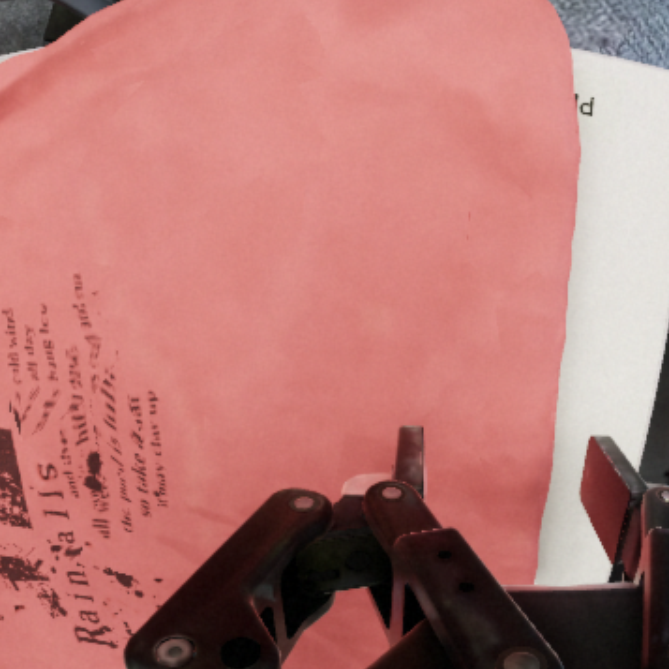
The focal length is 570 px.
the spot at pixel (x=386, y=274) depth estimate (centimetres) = 18.5
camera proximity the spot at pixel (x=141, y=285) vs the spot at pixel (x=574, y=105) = spot at pixel (x=574, y=105)
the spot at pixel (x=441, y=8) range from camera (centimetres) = 16.4
